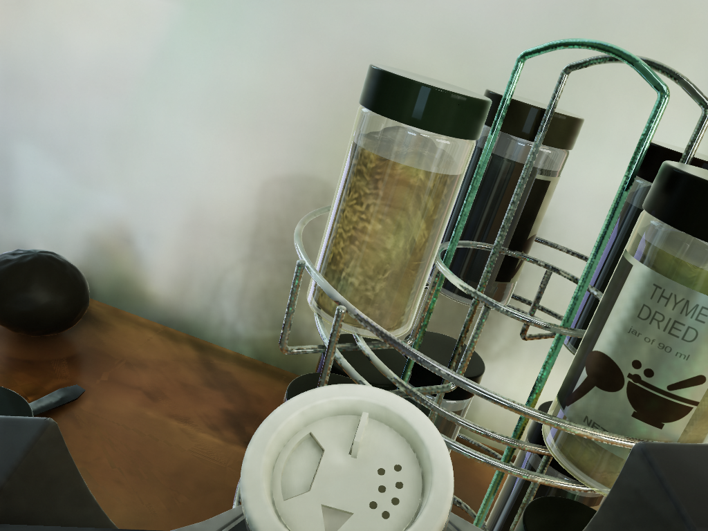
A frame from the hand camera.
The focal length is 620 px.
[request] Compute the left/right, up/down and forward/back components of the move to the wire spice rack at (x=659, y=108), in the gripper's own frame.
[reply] 89 mm to the right, 85 mm up and 75 mm forward.
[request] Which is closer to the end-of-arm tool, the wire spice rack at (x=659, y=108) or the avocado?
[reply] The wire spice rack.
